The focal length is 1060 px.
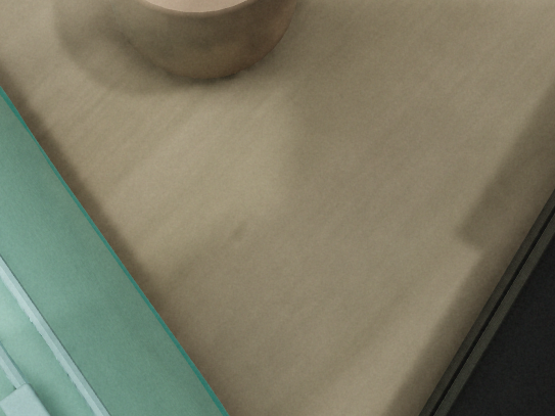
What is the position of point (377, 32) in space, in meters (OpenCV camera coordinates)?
(0.031, -0.055, 0.338)

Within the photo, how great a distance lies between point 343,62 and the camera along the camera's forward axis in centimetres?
33.6

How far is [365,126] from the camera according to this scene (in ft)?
1.092

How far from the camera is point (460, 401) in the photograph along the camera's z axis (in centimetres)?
27.3

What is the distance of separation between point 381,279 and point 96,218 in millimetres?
89

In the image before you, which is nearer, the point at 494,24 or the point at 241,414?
the point at 241,414

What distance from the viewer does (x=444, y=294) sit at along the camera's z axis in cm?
32.4

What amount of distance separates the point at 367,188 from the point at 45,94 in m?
0.105

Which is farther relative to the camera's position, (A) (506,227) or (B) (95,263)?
(A) (506,227)

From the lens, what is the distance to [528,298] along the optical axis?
277 millimetres

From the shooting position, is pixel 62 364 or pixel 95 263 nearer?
pixel 62 364

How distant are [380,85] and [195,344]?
99mm

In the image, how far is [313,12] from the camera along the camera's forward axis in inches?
13.34

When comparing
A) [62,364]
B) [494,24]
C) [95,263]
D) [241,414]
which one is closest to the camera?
[62,364]

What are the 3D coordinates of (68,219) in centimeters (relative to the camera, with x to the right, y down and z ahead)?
(-5.6, 0.3, 28.4)

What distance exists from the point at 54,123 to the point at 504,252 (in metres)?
0.144

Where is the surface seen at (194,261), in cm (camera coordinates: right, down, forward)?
(-2.5, 1.6, 32.4)

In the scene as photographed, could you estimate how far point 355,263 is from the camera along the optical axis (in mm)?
325

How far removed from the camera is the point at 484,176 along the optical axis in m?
0.331

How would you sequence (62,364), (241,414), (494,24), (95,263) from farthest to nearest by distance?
(494,24) → (241,414) → (95,263) → (62,364)

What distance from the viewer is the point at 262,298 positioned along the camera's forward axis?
0.322m

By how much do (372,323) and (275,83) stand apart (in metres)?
0.081

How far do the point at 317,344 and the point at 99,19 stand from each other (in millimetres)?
123
